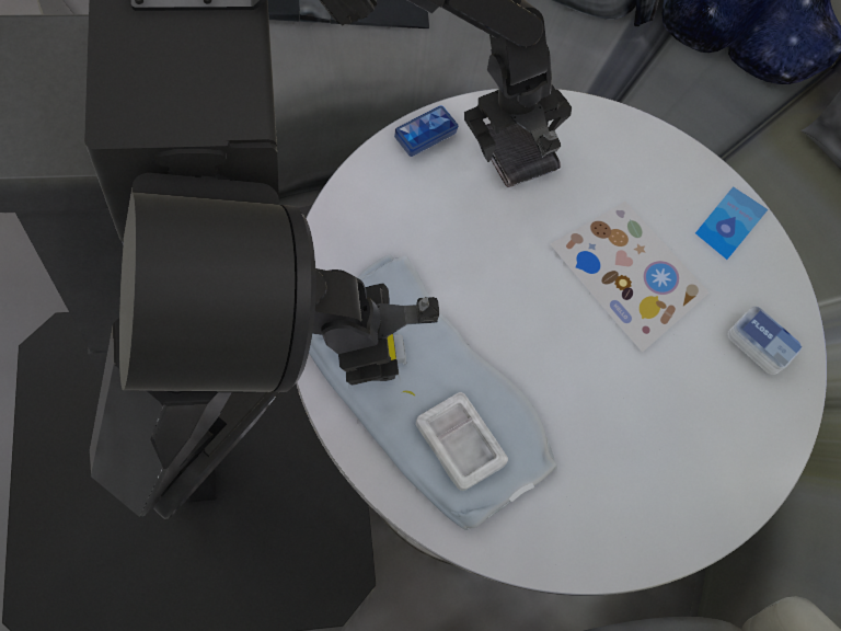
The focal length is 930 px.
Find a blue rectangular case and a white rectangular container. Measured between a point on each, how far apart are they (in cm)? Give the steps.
Blue rectangular case: pixel (434, 129), depth ≈ 143.2 cm
White rectangular container: pixel (472, 444), depth ≈ 122.8 cm
Difference across the image ≈ 45.8 cm
Depth difference = 143.2 − 122.8 = 20.4 cm
Distance = √(difference across the image² + depth difference²) = √(45.8² + 20.4²) = 50.1 cm
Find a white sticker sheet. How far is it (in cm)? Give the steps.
Pixel: (617, 245)
Edge pixels: (588, 222), (675, 322)
Size in the image = √((675 − 588)² + (322 − 222)²) = 133 px
Real size ≈ 19.9 cm
Distance from the camera = focal length × real size ÷ size in the image = 930 × 19.9 ÷ 133 = 139.2 cm
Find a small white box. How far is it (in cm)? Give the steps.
Pixel: (750, 330)
Edge pixels: (740, 318), (789, 362)
Size in the image = √((789 − 740)² + (362 − 318)²) = 66 px
Real size ≈ 9.1 cm
Distance from the camera = focal length × real size ÷ size in the image = 930 × 9.1 ÷ 66 = 128.2 cm
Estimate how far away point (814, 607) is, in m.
1.273
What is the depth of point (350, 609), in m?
1.568
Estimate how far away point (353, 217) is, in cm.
137.5
